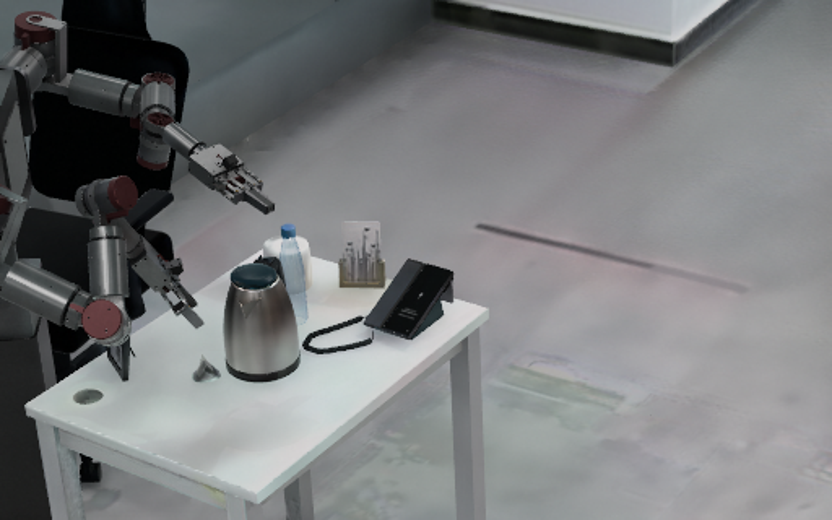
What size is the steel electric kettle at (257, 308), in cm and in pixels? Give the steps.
Physical size ≈ 24.7 cm
Opposite edges: (253, 261), (265, 381)
Apparent size = √((265 − 253)² + (381 − 261)²) = 121 px
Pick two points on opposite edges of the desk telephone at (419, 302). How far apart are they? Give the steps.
Physical size ≈ 9.8 cm
Opposite edges: (406, 293), (441, 318)
Apparent size = √((441 − 406)² + (318 − 293)²) = 43 px
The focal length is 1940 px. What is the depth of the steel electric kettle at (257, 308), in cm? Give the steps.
Depth = focal length × physical size / apparent size = 1940 × 24.7 / 121 = 396.0 cm
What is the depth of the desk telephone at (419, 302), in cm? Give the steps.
Depth = focal length × physical size / apparent size = 1940 × 9.8 / 43 = 442.1 cm
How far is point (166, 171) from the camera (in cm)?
515.2
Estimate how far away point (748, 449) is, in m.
5.071
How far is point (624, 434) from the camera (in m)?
5.157
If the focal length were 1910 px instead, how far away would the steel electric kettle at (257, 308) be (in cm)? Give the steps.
Depth = focal length × physical size / apparent size = 1910 × 24.7 / 121 = 389.9 cm
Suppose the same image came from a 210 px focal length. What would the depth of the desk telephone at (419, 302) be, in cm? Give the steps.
Depth = focal length × physical size / apparent size = 210 × 9.8 / 43 = 47.9 cm
